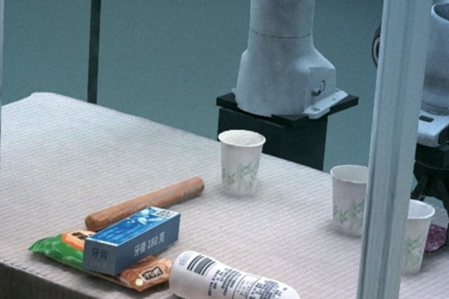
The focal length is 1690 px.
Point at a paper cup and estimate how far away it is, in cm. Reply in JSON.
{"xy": [237, 184], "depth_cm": 259.8}
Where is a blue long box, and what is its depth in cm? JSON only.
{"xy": [146, 226], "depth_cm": 233.7}
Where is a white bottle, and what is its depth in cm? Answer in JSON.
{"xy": [244, 294], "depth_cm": 216.0}
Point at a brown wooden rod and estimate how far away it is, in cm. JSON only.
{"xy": [179, 194], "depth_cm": 256.2}
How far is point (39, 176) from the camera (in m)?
2.647
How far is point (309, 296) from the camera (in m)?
2.280
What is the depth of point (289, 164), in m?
2.762
